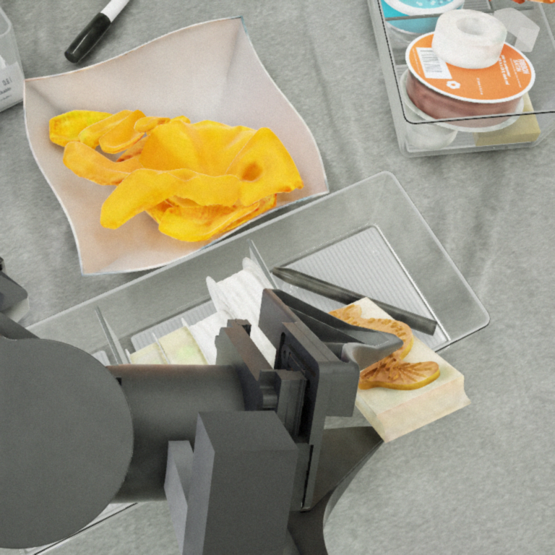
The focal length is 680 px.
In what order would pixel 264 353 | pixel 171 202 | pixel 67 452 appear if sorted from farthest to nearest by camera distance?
pixel 171 202 > pixel 264 353 > pixel 67 452

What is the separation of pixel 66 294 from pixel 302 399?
29.4 centimetres

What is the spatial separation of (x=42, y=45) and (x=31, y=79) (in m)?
0.11

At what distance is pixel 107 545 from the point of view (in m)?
0.43

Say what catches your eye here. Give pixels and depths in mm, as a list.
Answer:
- dark grey pen [413, 321]: 474 mm
- pale yellow rectangle [177, 346]: 400 mm

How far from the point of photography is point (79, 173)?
466 mm

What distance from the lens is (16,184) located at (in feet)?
1.77

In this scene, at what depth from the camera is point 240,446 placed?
196mm

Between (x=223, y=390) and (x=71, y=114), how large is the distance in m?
0.32

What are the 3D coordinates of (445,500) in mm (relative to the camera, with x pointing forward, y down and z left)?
(439, 143, -108)

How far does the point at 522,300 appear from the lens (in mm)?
498

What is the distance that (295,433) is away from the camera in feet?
0.86

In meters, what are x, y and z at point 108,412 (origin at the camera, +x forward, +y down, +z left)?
(0.198, 0.039, 0.049)

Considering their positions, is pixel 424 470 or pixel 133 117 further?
pixel 133 117

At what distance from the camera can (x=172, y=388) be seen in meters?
0.28

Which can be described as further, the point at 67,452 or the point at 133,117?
the point at 133,117

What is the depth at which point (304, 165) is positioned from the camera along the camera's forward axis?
49.5 cm

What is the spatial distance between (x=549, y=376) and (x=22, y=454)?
1.264ft
